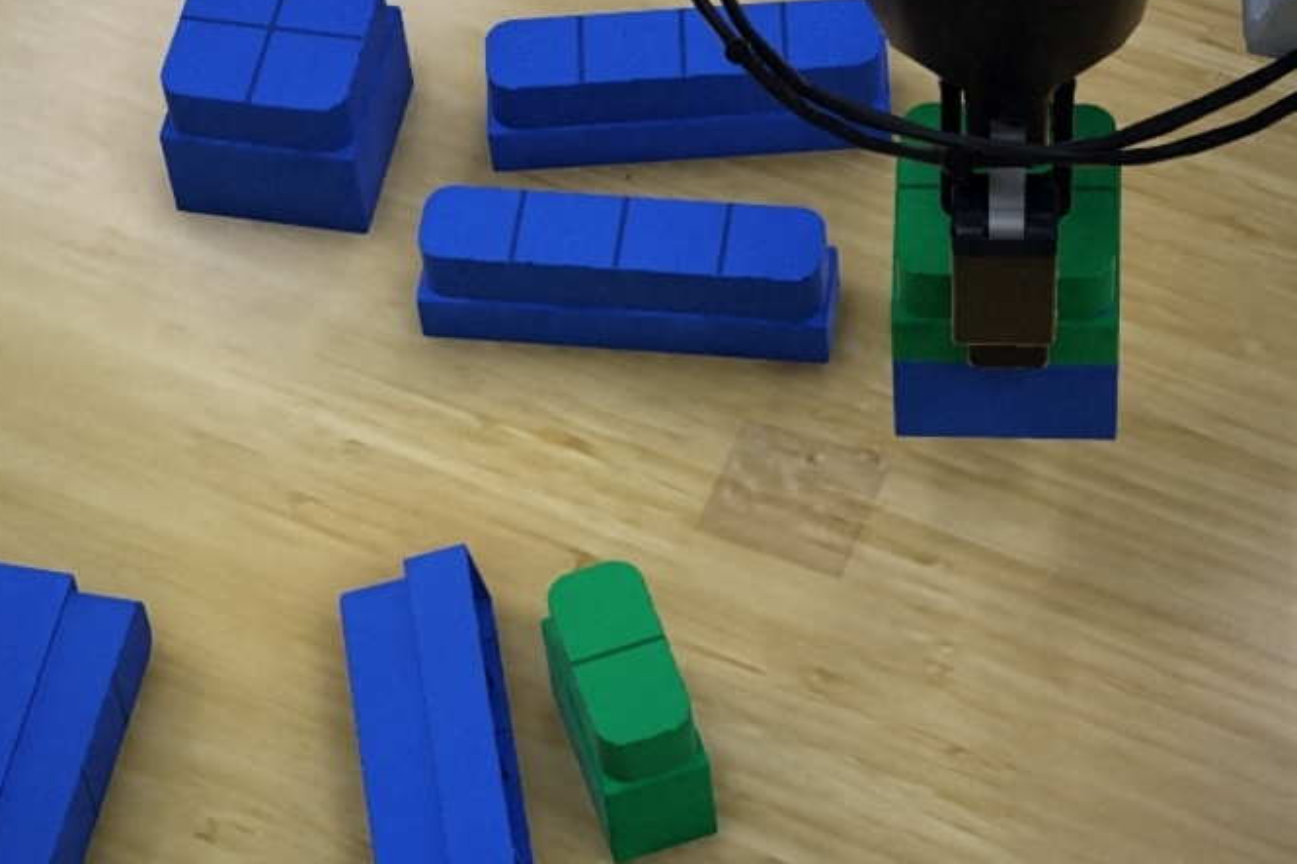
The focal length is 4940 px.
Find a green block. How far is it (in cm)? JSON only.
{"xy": [615, 753], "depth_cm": 136.4}
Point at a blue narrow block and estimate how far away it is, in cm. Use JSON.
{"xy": [412, 632], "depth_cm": 142.2}
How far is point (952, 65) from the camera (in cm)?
126.1
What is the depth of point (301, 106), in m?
1.50
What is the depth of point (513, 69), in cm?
153.0
